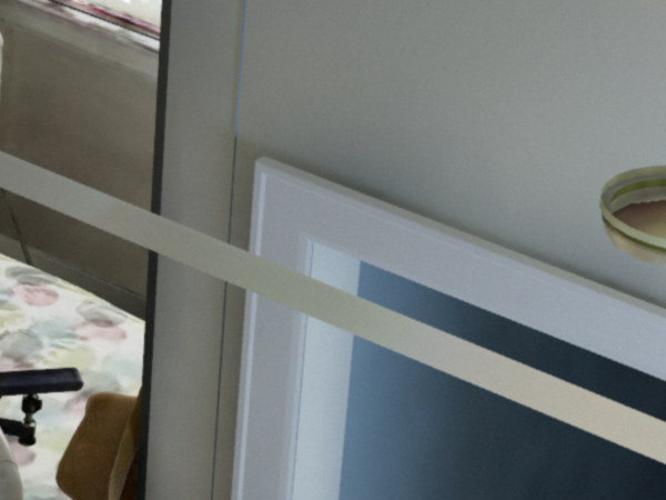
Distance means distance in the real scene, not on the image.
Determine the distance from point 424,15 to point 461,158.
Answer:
~0.6 feet.
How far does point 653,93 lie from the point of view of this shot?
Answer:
~10.6 feet.
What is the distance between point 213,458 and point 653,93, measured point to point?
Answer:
~3.2 feet.
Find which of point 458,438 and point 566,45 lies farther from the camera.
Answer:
Point 458,438.
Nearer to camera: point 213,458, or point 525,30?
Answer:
Point 525,30.
